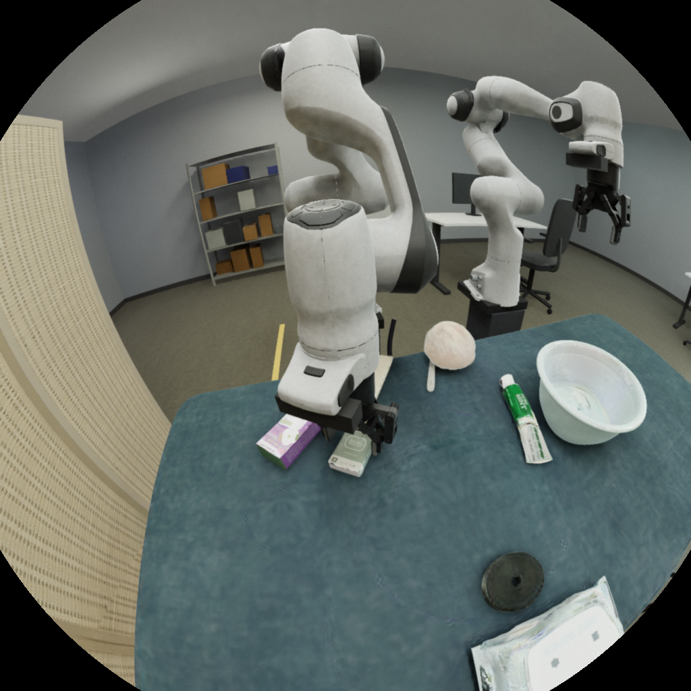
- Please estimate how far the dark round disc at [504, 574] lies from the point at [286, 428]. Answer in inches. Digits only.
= 15.7
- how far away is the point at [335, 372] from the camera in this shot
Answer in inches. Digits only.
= 10.3
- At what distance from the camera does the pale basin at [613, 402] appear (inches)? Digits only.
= 14.9
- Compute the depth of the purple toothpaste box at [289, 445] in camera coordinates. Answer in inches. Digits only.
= 16.3
